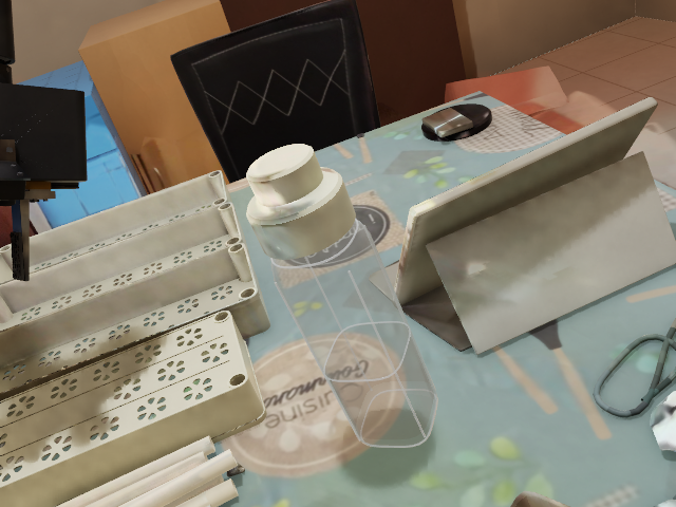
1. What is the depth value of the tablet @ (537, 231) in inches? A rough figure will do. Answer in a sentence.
The depth of the tablet @ (537, 231) is 24 in.
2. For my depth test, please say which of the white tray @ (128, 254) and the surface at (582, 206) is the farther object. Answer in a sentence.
Measured from the camera, the farther of the white tray @ (128, 254) and the surface at (582, 206) is the white tray @ (128, 254).
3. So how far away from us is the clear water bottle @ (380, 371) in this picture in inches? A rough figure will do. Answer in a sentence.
The clear water bottle @ (380, 371) is at a depth of 19 in.
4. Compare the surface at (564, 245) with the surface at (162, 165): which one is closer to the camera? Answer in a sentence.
In this photo, of the surface at (564, 245) and the surface at (162, 165), the one closer to the camera is the surface at (564, 245).
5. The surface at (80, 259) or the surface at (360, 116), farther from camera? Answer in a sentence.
Of the pair the surface at (80, 259) and the surface at (360, 116), the one farther out is the surface at (360, 116).
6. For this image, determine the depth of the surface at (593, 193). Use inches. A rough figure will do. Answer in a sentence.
The distance from the camera to the surface at (593, 193) is 24 in.
